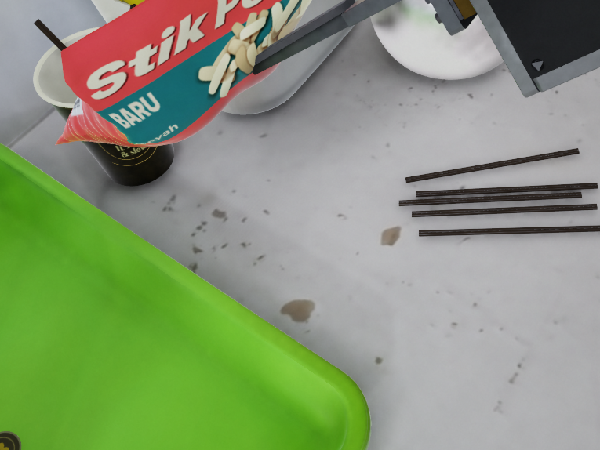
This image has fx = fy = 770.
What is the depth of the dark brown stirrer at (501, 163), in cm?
52.9
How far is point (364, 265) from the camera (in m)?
0.497
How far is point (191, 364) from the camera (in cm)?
46.0
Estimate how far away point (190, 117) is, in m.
0.305
